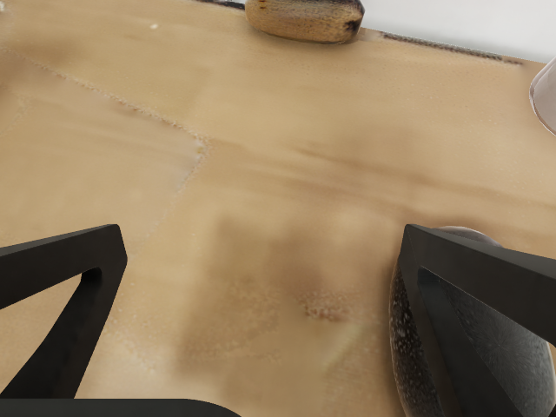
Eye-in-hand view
<question>Out of pixel (89, 238) and pixel (183, 114), which one is the farther away?</question>
<answer>That would be pixel (183, 114).</answer>
<question>What distance separates pixel (495, 144) from the camera?</question>
<answer>Roughly 20 cm.</answer>
<question>How far back from the lens is pixel (330, 228)?</question>
<answer>18 cm from the camera.</answer>
<question>How much distance separates the camera from pixel (412, 111)?</question>
<answer>Somewhere near 21 cm.</answer>
<question>How far away from the viewer does pixel (264, 178) sit?</question>
<answer>That's 19 cm.</answer>
